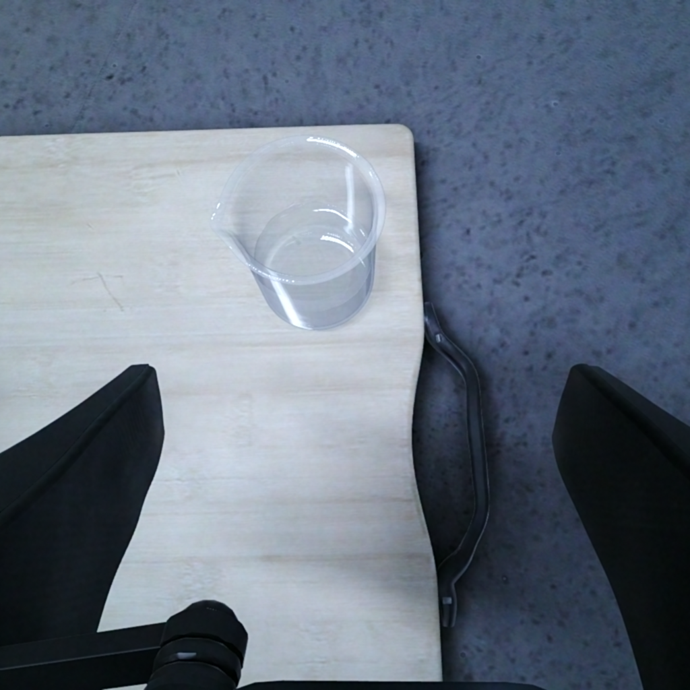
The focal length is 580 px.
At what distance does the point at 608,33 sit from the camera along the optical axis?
28.2 centimetres

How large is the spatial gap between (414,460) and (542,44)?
0.21 metres

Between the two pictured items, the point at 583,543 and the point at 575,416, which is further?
the point at 583,543

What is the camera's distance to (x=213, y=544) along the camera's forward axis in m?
0.20

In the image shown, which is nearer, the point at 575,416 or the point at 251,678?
the point at 575,416

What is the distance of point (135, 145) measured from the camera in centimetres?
24.9

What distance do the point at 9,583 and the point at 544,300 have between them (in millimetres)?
220

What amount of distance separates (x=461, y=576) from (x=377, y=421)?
0.219 ft

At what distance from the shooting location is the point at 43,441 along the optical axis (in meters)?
0.09

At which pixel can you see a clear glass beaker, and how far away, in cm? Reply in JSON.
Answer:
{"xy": [324, 279], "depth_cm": 16.5}

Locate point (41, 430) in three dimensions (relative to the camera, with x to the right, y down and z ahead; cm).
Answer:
(-5.0, 1.4, 9.5)

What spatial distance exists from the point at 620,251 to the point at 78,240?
0.751 ft

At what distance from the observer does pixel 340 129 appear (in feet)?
0.81

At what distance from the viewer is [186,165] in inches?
9.68

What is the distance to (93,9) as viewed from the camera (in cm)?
29.4

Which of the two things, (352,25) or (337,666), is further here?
(352,25)

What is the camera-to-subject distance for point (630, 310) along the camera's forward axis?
24.5 centimetres

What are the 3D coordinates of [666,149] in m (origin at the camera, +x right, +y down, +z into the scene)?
(0.146, -0.089, 0.265)
